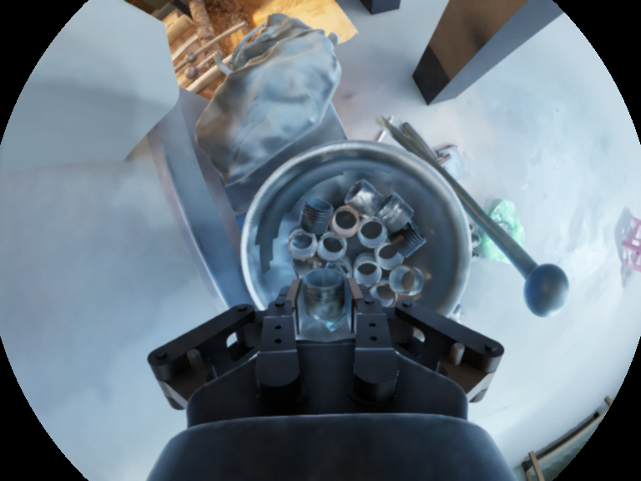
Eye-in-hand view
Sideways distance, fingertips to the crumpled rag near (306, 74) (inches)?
Left 0.5 inches.
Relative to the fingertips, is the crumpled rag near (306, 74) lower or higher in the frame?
Higher.
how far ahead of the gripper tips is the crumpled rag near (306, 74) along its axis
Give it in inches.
Approx. 1.0 inches.
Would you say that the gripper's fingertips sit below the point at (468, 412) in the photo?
No.
